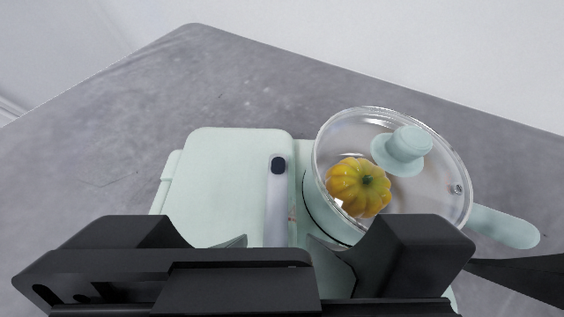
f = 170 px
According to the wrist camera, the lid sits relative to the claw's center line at 0.06 m up.
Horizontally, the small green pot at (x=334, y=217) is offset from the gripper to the right.
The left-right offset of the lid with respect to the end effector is 0.10 m right.
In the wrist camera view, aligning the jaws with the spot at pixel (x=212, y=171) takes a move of 0.09 m left and 0.02 m up.
